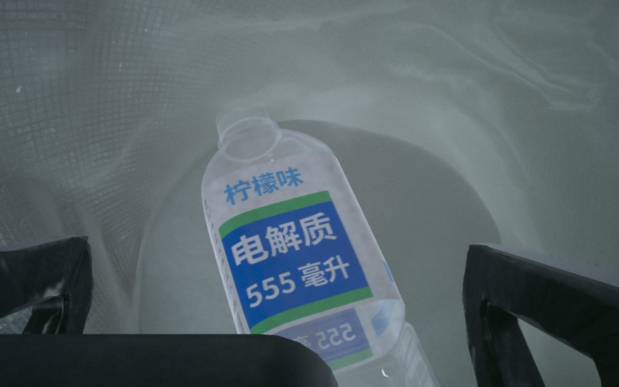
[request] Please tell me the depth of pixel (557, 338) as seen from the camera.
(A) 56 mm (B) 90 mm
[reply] (B) 90 mm
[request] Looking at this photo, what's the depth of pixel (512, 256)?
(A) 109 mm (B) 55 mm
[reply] (A) 109 mm
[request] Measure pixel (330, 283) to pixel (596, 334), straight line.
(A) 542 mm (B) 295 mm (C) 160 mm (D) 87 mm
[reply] (C) 160 mm
